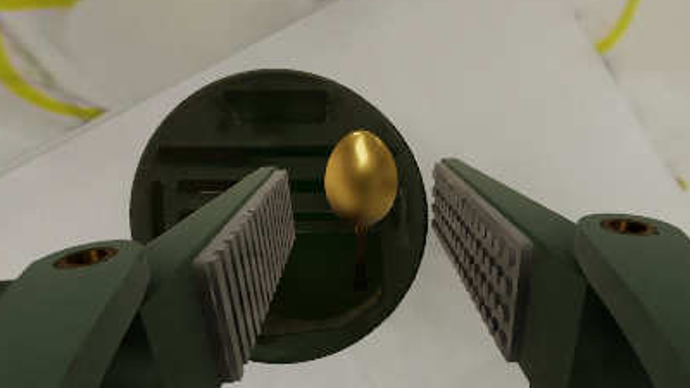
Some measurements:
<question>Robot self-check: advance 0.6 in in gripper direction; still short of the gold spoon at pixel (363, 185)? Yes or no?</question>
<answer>Yes.</answer>
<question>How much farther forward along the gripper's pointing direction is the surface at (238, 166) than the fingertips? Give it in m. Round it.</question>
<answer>0.08</answer>
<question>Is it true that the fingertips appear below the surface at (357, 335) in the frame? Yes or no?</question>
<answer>No.</answer>
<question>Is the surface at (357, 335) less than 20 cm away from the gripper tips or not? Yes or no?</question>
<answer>Yes.</answer>
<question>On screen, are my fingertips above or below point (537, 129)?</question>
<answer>Below.</answer>
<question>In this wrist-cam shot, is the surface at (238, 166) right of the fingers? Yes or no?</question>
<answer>No.</answer>
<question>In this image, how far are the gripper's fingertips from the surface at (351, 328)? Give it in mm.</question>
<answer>90</answer>
